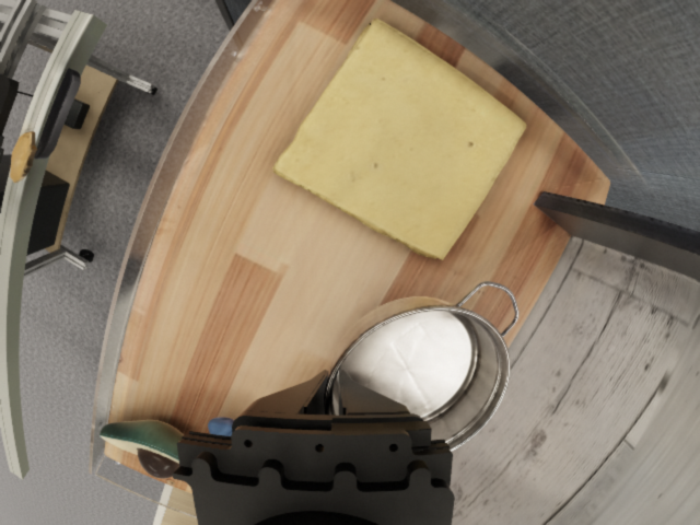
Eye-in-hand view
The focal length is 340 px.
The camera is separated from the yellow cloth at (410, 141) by 18.0 centimeters.
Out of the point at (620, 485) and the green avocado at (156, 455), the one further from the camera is the green avocado at (156, 455).
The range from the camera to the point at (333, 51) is 16.6 centimeters.
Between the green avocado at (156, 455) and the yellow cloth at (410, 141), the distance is 24.9 centimeters.
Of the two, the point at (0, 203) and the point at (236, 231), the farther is the point at (0, 203).
